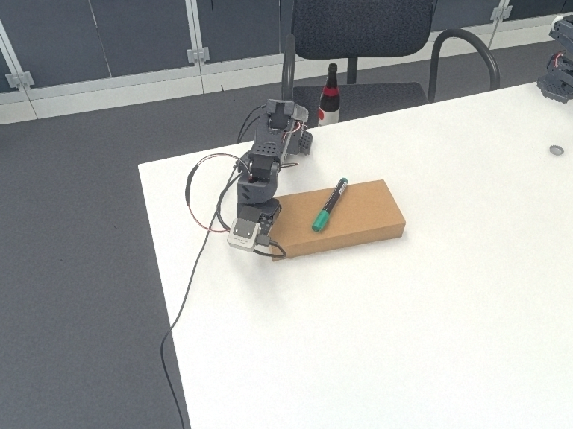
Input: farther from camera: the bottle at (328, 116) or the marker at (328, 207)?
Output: bottle
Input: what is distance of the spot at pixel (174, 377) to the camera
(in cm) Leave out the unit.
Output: 154.9
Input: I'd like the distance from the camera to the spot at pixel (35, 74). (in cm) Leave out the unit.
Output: 222.6
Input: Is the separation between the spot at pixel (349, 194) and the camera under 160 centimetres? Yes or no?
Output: yes
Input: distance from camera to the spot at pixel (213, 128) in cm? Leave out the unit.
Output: 234.4
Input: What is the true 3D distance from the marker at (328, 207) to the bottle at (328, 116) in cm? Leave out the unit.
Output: 57.9
